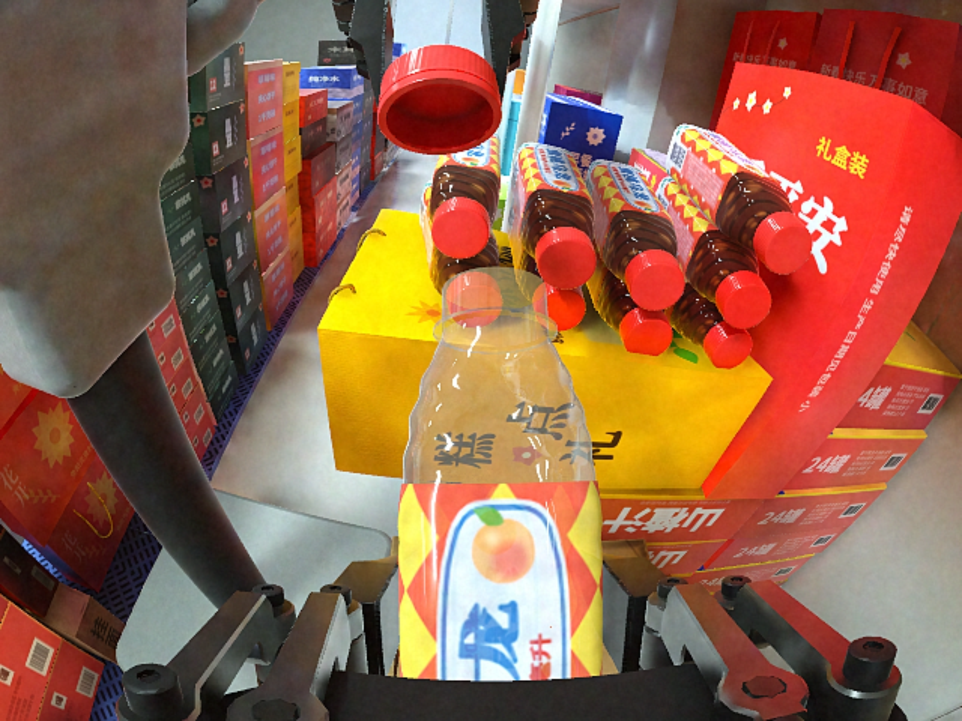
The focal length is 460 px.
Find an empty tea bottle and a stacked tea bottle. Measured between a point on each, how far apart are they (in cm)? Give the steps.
Empty tea bottle: at (495, 368), depth: about 11.7 cm
Stacked tea bottle: at (699, 158), depth: about 32.3 cm
Offset across the image: about 24.5 cm
Depth offset = 32.3 - 11.7 = 20.6 cm
Total distance = sqrt(offset across the image^2 + depth offset^2) = sqrt(24.5^2 + 20.6^2) = 32.0 cm
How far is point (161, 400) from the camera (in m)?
0.45
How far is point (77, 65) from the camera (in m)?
0.19
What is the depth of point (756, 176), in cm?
26.9
